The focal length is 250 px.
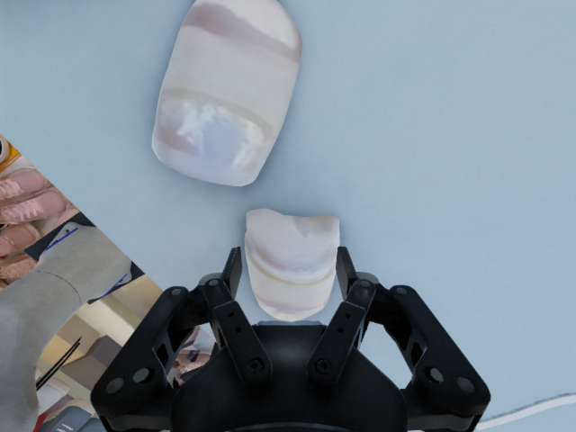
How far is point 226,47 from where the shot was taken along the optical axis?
13.9 cm

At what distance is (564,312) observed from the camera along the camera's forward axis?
240 mm

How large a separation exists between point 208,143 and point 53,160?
13.6 cm

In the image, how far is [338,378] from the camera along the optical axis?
92 millimetres

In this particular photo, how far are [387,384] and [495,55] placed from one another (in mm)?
191

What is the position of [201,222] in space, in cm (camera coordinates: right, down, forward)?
(-7.1, 0.5, 20.6)

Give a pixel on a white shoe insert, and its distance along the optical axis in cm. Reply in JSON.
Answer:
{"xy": [306, 283], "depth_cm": 19.6}

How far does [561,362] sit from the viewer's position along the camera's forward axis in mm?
270

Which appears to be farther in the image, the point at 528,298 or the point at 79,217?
the point at 79,217

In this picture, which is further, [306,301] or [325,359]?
[306,301]

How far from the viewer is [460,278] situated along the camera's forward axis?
0.225 metres

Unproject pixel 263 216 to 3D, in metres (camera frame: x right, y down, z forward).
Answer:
(-0.019, 0.000, 0.194)

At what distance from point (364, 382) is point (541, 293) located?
24.5cm

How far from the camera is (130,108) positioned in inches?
6.67

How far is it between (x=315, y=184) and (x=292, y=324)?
0.105 meters

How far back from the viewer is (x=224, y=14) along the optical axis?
0.446 ft

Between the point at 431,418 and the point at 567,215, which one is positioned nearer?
the point at 431,418

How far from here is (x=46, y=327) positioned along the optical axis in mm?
413
